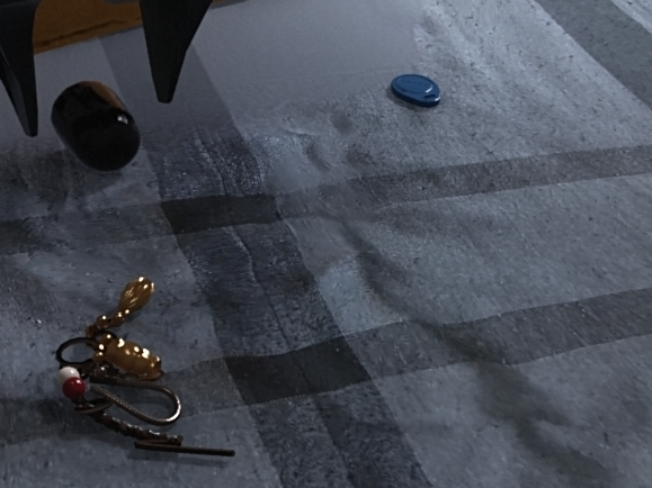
**Question:** camera to the black round cap @ x=95, y=127 distance pls
In centimetres, please. Reply in plain English.
**Answer:** 52.9 centimeters.

**Question:** Camera-wise, the spot at x=72, y=150 or the spot at x=63, y=25, which is closer? Reply in plain English.
**Answer:** The closer one is the spot at x=72, y=150.

**Question:** Report the depth value at the blue key fob tag @ x=429, y=93. In centimetres, please. Reply in plain English.
**Answer:** The depth is 63.5 centimeters.

**Question:** How far from the camera would you say the spot at x=134, y=280 is? In centimetres, please. Reply in plain English.
**Answer:** Estimated at 46.9 centimeters.

**Question:** What is the depth value of the spot at x=97, y=390? In centimetres, please. Reply in plain English.
**Answer:** Close to 41.4 centimeters.

